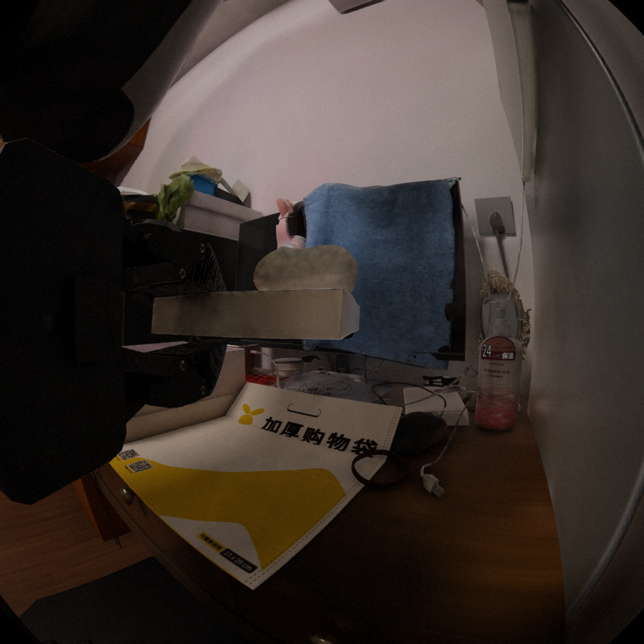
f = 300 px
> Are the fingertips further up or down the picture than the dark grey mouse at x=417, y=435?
up
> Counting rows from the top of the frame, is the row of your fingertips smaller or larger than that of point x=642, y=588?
smaller
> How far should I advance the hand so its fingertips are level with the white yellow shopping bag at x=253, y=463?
~9.5 cm
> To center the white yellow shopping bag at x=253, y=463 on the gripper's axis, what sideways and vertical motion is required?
1.5 cm to the left, then 16.0 cm down
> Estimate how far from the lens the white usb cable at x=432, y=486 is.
~23.5 cm
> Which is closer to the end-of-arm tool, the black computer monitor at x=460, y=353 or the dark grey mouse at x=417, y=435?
the dark grey mouse
